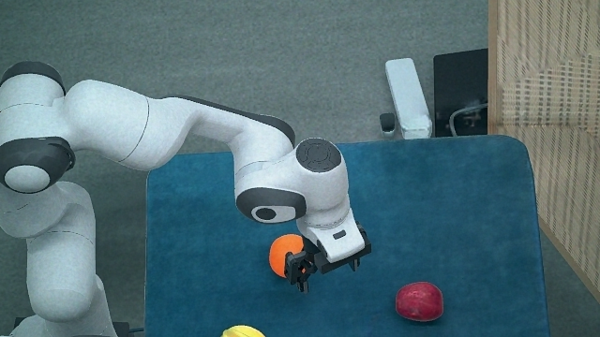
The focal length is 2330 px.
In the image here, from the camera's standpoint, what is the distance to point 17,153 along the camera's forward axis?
3.456 meters

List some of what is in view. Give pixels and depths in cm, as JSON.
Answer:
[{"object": "dark red apple", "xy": [413, 304], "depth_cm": 403.1}]

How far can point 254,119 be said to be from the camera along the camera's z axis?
3.702 m

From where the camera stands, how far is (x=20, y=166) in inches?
136.20

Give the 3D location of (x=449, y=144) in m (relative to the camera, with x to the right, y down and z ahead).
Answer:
(0.278, -0.044, 4.328)

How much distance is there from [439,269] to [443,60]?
129.9 cm

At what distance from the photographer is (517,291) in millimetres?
4114

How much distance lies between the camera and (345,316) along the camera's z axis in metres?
4.103

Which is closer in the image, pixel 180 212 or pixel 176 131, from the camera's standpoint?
pixel 176 131

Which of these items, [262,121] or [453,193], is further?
[453,193]

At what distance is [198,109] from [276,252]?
21.86 inches

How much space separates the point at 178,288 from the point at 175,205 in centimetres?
18.8

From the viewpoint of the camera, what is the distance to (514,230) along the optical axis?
13.769 ft

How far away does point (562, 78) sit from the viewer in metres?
4.588

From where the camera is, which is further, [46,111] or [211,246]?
[211,246]

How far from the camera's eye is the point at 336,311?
13.489 feet

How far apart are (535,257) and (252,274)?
0.506m

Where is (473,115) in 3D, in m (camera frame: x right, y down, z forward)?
(0.393, -0.120, 5.270)
